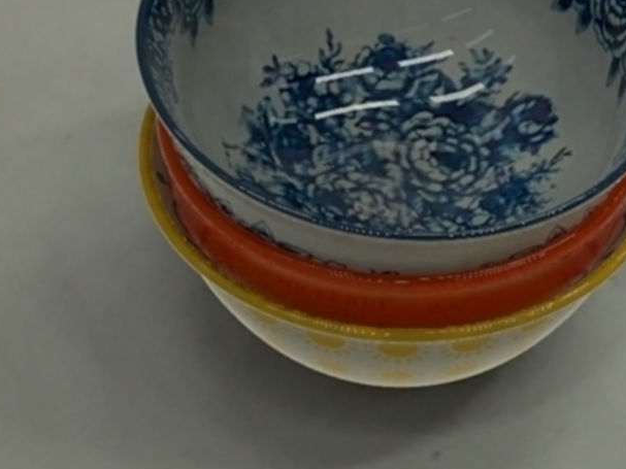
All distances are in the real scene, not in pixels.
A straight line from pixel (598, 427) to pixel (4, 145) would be 17.9 cm long.
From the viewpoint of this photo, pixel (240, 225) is 50.4 cm away.
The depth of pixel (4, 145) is 62.2 cm.
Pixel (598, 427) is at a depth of 55.4 cm.
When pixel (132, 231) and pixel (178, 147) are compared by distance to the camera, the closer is pixel (178, 147).
